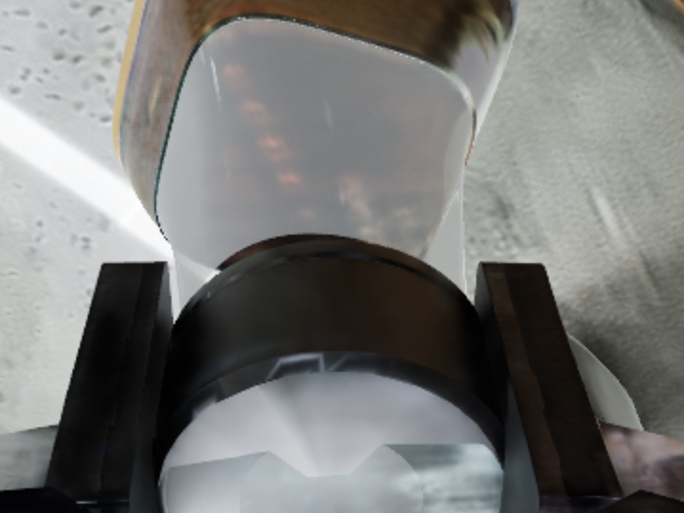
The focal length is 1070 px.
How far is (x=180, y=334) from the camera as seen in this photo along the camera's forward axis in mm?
111

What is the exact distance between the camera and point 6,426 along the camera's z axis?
37.8 centimetres

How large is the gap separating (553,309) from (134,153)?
0.297 ft

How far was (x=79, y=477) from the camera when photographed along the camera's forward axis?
0.087 meters

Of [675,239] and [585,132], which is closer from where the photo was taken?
[585,132]

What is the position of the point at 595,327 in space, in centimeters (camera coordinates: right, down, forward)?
(8.5, 2.4, 36.4)

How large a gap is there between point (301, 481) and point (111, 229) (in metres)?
0.245

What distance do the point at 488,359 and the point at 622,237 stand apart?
24.7 cm

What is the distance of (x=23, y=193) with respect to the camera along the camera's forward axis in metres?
0.328

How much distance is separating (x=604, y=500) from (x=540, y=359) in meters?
0.018

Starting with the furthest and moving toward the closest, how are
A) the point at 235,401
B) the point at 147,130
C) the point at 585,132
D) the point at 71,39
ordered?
the point at 585,132
the point at 71,39
the point at 147,130
the point at 235,401

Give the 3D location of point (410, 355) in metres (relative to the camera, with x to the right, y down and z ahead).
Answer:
(0.006, 0.009, 0.097)

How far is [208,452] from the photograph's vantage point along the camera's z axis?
10.0cm

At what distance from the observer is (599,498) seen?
0.289 feet

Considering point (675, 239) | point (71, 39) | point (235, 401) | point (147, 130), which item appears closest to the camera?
point (235, 401)

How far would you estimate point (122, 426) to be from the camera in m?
0.092

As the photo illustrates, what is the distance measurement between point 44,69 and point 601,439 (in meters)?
0.249

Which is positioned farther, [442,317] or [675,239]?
[675,239]

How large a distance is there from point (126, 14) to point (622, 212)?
6.46 inches

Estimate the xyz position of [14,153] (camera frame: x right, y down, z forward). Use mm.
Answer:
(-100, -31, 320)

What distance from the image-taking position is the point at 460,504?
0.345ft

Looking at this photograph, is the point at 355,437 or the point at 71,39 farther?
the point at 71,39

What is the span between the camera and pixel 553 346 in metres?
0.105
